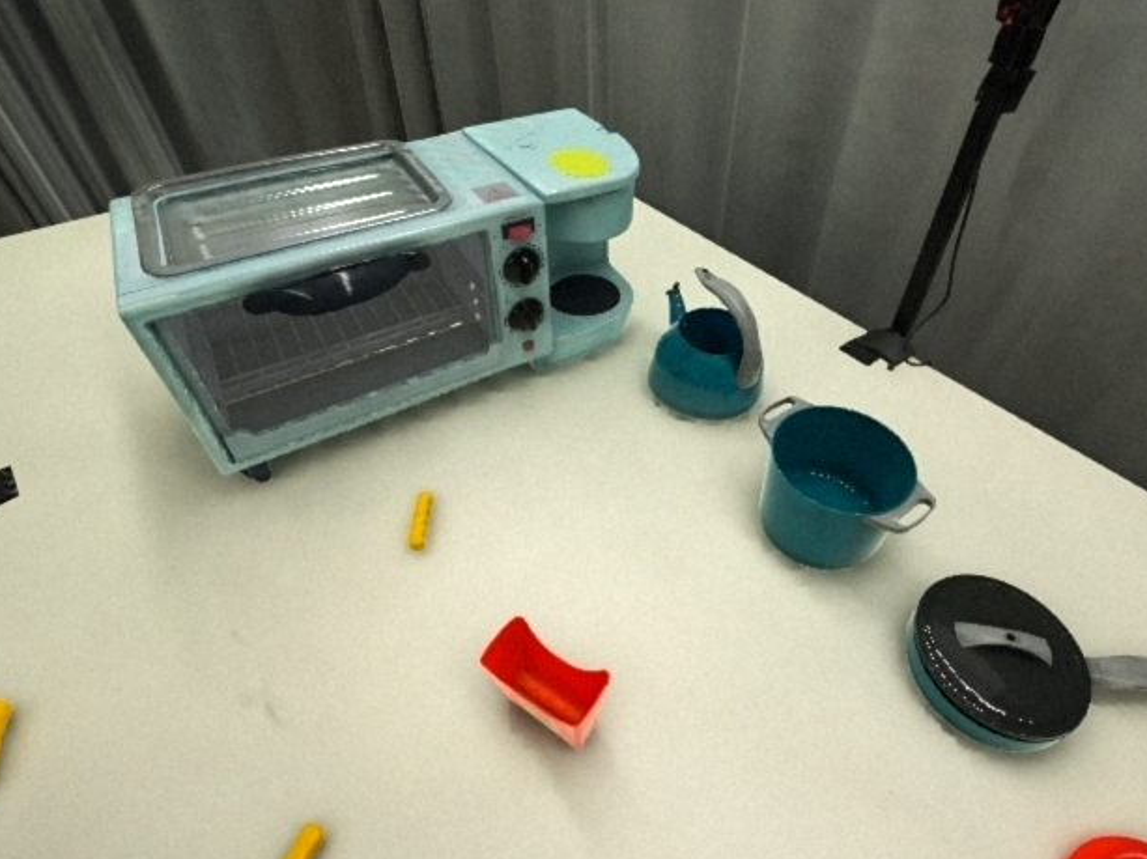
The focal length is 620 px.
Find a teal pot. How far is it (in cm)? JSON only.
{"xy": [860, 462], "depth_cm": 55.1}
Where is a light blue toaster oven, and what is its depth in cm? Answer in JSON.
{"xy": [378, 309], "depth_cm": 51.4}
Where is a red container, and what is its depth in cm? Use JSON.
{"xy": [593, 684], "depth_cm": 39.0}
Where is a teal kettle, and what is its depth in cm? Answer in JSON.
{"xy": [718, 350], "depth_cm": 70.9}
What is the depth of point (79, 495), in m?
0.539
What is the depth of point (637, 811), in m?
0.378
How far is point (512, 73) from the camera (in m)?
1.346
